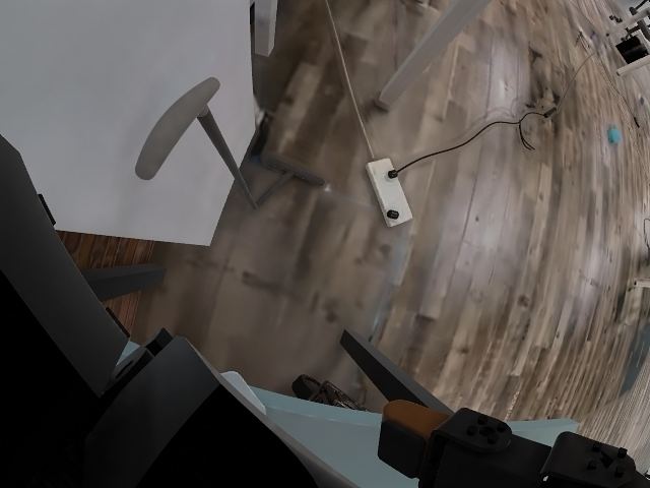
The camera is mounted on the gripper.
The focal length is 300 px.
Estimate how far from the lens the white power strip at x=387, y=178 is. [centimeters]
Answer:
95.5 cm
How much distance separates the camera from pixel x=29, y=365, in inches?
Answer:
0.7 in
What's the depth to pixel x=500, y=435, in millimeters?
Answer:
74 mm
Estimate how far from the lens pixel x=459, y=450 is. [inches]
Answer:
3.0 in
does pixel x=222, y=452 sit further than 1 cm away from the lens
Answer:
Yes
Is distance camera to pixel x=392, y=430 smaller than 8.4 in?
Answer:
Yes
